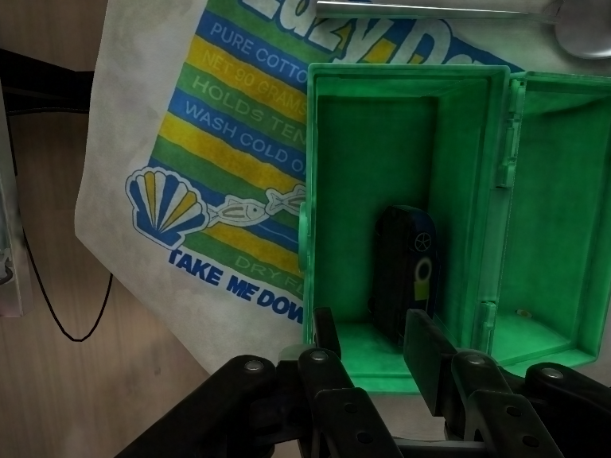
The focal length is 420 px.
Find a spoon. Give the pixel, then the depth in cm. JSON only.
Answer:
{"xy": [609, 37], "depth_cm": 20.8}

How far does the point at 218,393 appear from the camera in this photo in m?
0.099

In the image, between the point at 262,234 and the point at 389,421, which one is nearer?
the point at 262,234

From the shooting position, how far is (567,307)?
0.226m

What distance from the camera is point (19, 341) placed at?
127.7 centimetres

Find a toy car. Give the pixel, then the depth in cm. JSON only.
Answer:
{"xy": [397, 284], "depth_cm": 21.0}

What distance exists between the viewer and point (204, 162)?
0.729 ft

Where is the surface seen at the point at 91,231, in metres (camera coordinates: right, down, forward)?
(-0.136, 0.002, 0.260)

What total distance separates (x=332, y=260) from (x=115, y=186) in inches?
5.14

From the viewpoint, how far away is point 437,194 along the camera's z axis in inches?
8.42

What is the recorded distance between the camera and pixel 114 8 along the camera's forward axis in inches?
8.03

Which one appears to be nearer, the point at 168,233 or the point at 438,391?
the point at 438,391

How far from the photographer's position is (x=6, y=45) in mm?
1097

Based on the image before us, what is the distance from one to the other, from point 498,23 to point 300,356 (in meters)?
0.191

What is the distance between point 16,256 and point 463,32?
49.5 cm

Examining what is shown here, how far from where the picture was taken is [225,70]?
209mm

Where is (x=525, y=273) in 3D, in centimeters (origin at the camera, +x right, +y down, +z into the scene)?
(12.1, 2.4, 23.6)

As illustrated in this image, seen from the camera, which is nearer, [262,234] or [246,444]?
[246,444]

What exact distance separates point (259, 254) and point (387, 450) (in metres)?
0.165
